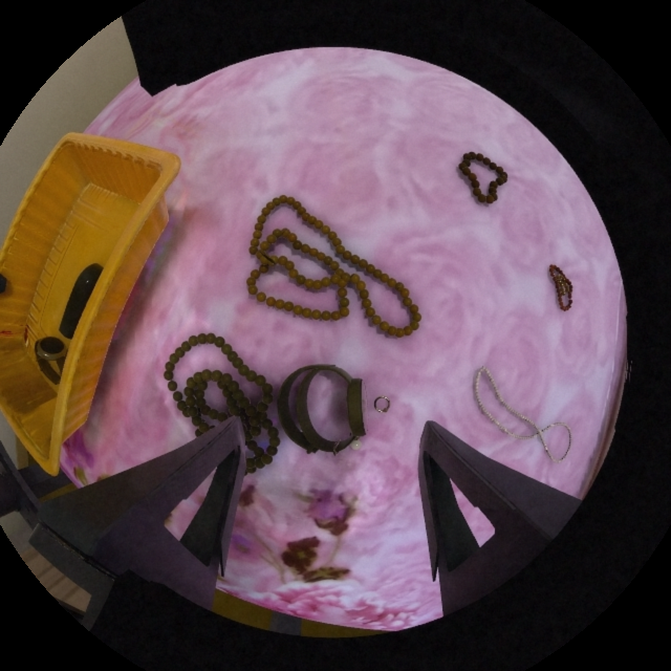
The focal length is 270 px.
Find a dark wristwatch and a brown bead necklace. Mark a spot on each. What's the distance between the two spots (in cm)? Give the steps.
Dark wristwatch: at (360, 418), depth ~ 15.4 cm
Brown bead necklace: at (265, 260), depth ~ 18.4 cm
Difference across the image ~ 12.4 cm
Depth difference = 18.4 - 15.4 = 3.0 cm
Distance = sqrt(difference across the image**2 + depth difference**2) = sqrt(12.4**2 + 3.0**2) = 12.8 cm
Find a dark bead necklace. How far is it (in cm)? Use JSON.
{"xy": [230, 393], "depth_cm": 18.1}
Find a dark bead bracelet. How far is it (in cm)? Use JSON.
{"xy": [470, 155], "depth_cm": 20.5}
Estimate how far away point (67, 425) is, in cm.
13.1
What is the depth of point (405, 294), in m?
0.194
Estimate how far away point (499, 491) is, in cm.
4.7
